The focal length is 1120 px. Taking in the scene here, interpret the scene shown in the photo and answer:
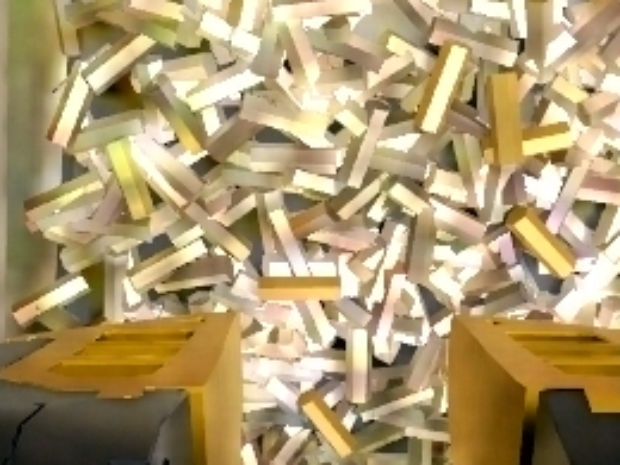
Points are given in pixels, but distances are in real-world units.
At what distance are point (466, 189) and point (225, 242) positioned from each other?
39 millimetres

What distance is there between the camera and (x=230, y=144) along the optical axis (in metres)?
0.169

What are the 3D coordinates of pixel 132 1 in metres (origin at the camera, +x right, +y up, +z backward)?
(-0.025, 0.033, -0.160)

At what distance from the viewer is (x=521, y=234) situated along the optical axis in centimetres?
17.1

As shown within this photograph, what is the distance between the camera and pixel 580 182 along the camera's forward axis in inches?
6.74

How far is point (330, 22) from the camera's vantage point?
162 mm

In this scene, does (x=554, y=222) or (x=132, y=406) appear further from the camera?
(x=554, y=222)

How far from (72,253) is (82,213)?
0.010m

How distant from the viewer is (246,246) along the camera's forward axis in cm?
18.1

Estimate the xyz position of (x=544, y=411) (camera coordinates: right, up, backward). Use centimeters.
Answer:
(1.9, -1.5, -9.2)

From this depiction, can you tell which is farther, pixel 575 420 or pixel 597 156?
pixel 597 156

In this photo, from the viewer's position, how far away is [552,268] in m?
0.174

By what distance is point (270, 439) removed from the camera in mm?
202

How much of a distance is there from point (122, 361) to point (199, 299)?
7.4 cm

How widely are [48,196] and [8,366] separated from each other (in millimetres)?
73

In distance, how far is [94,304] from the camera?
19.3cm

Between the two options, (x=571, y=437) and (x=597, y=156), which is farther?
(x=597, y=156)

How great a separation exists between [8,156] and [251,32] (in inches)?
1.97

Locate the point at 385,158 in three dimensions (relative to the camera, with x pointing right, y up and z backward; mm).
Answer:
(11, 11, -169)

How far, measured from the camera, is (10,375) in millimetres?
102

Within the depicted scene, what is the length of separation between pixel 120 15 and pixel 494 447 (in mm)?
91
